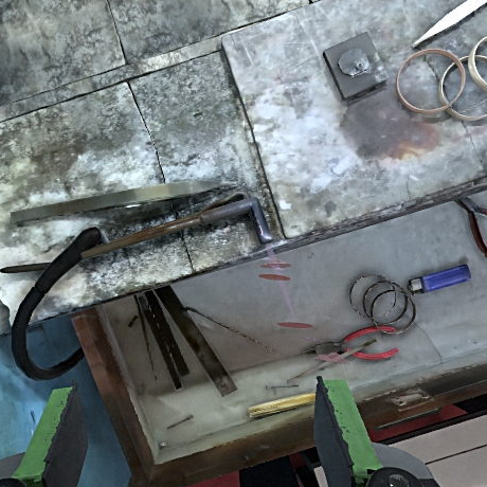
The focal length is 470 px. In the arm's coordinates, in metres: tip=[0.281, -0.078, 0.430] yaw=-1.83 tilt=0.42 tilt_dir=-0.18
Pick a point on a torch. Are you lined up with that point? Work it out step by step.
Torch: pixel (57, 268)
Spot straight below the gripper: (217, 306)
Gap right in the picture ≈ -0.159 m
Gap up in the picture ≈ 0.055 m
Picture right, in the arm's axes = (cos(yaw), sin(yaw)) = (cos(-1.83), sin(-1.83)) = (-0.256, -0.967)
Picture up, in the arm's axes = (-sin(yaw), cos(yaw)) = (0.967, -0.256)
Move = gap right · picture right + gap up · picture up = -0.159 · (-0.256, -0.967) + 0.055 · (0.967, -0.256) = (0.094, 0.140) m
Goal = tip + move = (0.281, -0.078) + (0.094, 0.140) = (0.375, 0.062) m
Distance to move = √(0.094² + 0.140²) = 0.169 m
Lined up (within 0.02 m)? 0.169 ≥ 0.02, so no
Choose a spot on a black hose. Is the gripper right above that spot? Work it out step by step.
Black hose: pixel (25, 360)
Spot straight below the gripper: (217, 306)
Gap right in the picture ≈ -0.203 m
Gap up in the picture ≈ -0.040 m
Picture right, in the arm's axes = (cos(yaw), sin(yaw)) = (cos(-1.83), sin(-1.83)) = (-0.256, -0.967)
Picture up, in the arm's axes = (-sin(yaw), cos(yaw)) = (0.967, -0.256)
Move = gap right · picture right + gap up · picture up = -0.203 · (-0.256, -0.967) + (-0.040) · (0.967, -0.256) = (0.013, 0.207) m
Goal = tip + move = (0.281, -0.078) + (0.013, 0.207) = (0.294, 0.129) m
Distance to move = √(0.013² + 0.207²) = 0.207 m
Lined up (within 0.02 m)? 0.207 ≥ 0.02, so no
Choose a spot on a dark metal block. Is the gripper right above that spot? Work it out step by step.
Dark metal block: pixel (358, 59)
Spot straight below the gripper: (217, 306)
Gap right in the picture ≈ 0.148 m
Gap up in the picture ≈ 0.248 m
Picture right, in the arm's axes = (cos(yaw), sin(yaw)) = (cos(-1.83), sin(-1.83)) = (-0.256, -0.967)
Picture up, in the arm's axes = (-sin(yaw), cos(yaw)) = (0.967, -0.256)
Move = gap right · picture right + gap up · picture up = 0.148 · (-0.256, -0.967) + 0.248 · (0.967, -0.256) = (0.202, -0.207) m
Goal = tip + move = (0.281, -0.078) + (0.202, -0.207) = (0.483, -0.285) m
Distance to move = √(0.202² + (-0.207)²) = 0.289 m
Lined up (within 0.02 m)? 0.289 ≥ 0.02, so no
